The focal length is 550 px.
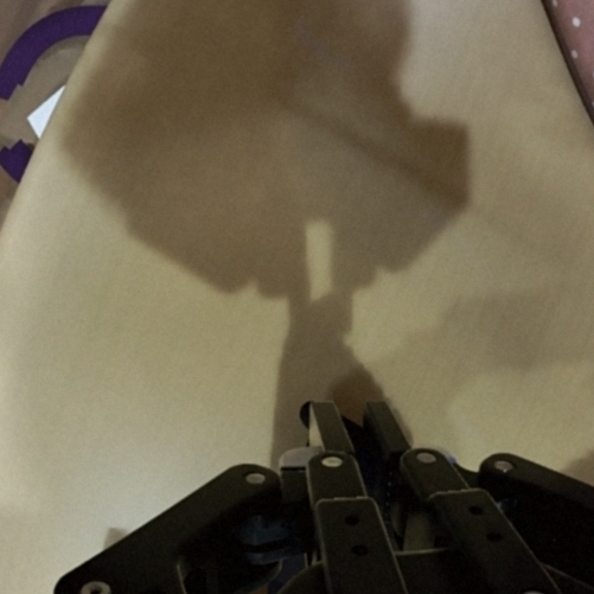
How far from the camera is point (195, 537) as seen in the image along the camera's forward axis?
0.10 metres

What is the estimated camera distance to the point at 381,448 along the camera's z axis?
144 millimetres

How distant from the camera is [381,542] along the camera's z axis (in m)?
0.09

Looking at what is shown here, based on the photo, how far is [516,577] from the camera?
7.6 cm

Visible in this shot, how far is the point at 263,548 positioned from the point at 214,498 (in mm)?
21

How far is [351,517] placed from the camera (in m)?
0.10

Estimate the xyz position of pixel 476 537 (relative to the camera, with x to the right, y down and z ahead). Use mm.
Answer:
(32, 42, 88)

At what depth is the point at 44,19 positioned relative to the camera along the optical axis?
425mm

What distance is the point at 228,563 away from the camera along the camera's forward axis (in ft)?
0.39

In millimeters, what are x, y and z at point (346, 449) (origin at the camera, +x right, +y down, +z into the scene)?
(13, 39, 136)

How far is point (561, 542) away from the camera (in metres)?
0.11

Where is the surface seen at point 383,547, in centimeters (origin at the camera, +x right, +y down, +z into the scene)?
(1.5, 4.2, 8.6)

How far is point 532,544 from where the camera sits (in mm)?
120
